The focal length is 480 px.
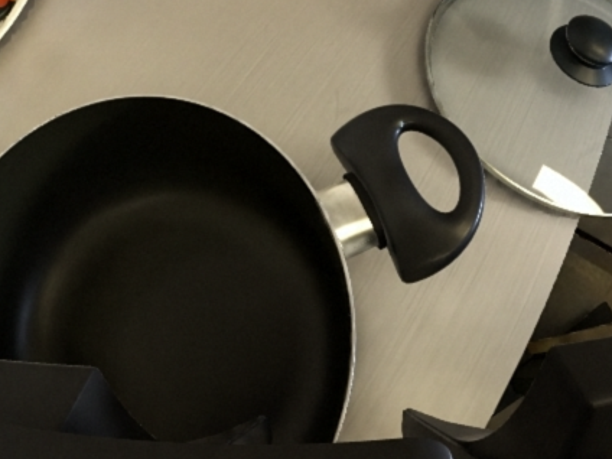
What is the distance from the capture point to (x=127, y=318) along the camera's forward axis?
30.5cm

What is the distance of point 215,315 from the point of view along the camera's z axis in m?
0.30

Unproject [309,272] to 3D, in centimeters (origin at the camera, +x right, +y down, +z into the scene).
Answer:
(0.2, 2.6, 29.5)

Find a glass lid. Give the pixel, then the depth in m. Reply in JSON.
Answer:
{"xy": [606, 100], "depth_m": 0.285}

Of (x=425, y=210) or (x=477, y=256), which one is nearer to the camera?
(x=425, y=210)

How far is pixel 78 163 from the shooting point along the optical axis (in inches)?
11.05

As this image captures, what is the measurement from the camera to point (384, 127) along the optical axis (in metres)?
0.21

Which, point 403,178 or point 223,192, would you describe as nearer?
point 403,178

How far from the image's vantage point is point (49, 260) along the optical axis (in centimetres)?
31.2

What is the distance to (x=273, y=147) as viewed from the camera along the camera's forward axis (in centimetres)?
21.6

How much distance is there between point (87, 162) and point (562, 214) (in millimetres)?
320

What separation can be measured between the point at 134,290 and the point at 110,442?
0.29 metres

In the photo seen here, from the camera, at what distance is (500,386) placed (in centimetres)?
26.7

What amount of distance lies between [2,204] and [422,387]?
0.934ft

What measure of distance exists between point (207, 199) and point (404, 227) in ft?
0.54

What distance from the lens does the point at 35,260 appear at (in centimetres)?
30.4

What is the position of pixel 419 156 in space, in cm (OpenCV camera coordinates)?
(7.8, -5.1, 32.0)

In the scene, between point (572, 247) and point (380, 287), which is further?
point (572, 247)
